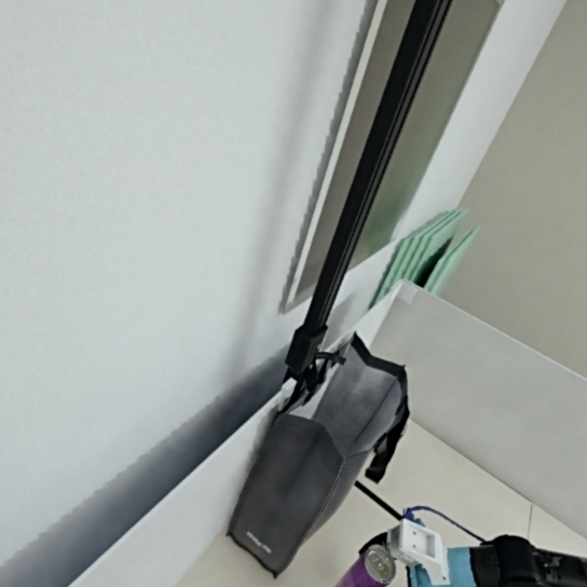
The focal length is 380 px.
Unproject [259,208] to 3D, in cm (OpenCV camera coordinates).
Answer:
(-4.3, -10.7, 48.6)

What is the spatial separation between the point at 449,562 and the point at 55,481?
0.538 meters

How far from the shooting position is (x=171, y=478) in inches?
27.78

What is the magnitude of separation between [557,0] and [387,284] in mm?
1183

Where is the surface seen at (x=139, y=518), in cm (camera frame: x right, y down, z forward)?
(-27.6, 40.6, 68.3)

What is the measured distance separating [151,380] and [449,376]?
829 millimetres

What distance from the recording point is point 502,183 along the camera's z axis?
1.814 m

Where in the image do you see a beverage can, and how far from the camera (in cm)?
(364, 572), 57.9 cm

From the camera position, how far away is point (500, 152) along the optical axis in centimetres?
177.7

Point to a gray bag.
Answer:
(284, 508)

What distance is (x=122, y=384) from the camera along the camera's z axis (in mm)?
444

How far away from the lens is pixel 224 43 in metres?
0.321

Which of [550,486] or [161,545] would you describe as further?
[550,486]

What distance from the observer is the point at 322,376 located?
733 mm

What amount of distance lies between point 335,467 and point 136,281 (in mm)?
373

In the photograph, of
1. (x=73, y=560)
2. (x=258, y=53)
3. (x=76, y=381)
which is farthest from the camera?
(x=73, y=560)

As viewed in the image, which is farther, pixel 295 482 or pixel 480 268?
pixel 480 268

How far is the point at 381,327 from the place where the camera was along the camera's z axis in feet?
3.614

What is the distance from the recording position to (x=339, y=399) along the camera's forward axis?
0.828m
